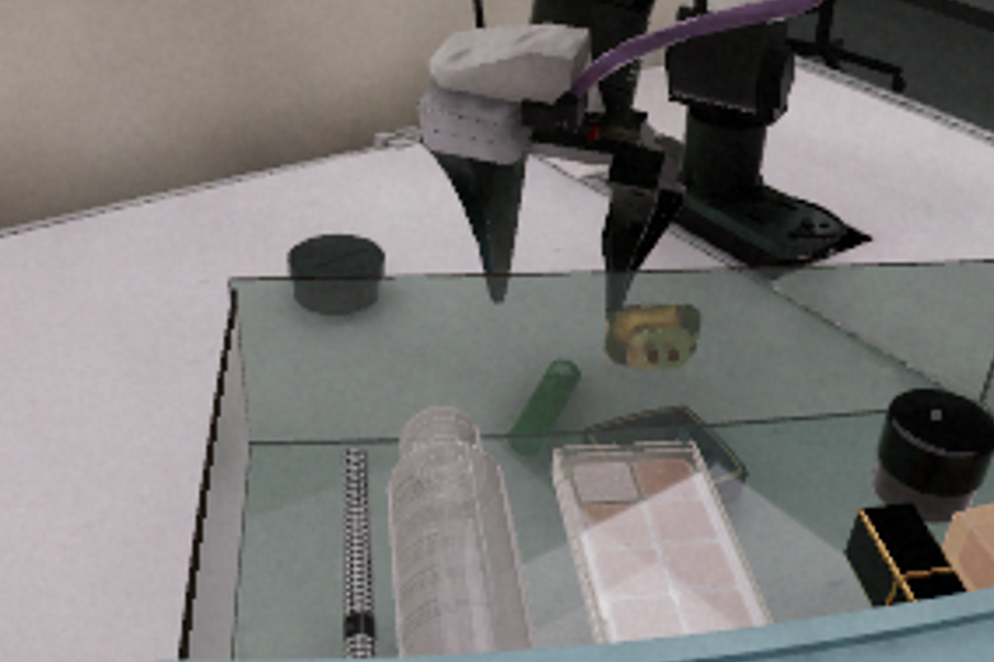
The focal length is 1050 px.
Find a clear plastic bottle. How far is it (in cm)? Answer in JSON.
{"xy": [463, 569], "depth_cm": 28.5}
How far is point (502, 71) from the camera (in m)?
0.39
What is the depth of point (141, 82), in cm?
79.6
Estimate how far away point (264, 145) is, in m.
0.88
